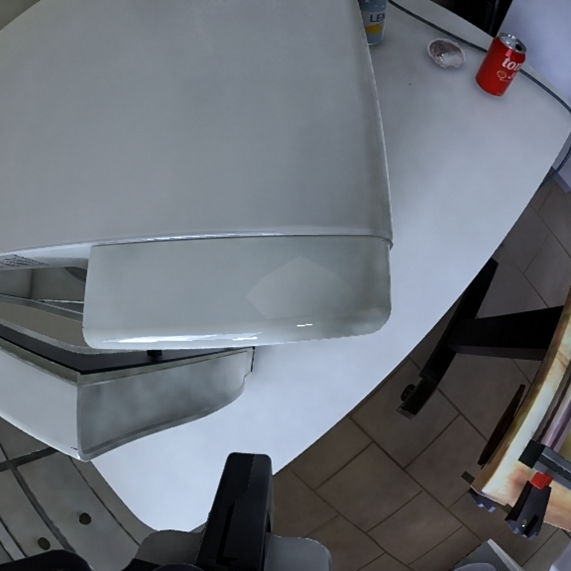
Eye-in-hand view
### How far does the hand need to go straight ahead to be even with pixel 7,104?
~0.065 m.

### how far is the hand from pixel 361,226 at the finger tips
~0.076 m.

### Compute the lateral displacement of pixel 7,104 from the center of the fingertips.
Left: 0.188 m.

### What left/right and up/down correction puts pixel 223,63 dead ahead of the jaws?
Left: 0.017 m, up: 0.137 m.

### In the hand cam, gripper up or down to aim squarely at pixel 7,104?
Up.

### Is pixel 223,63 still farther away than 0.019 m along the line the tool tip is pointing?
Yes.

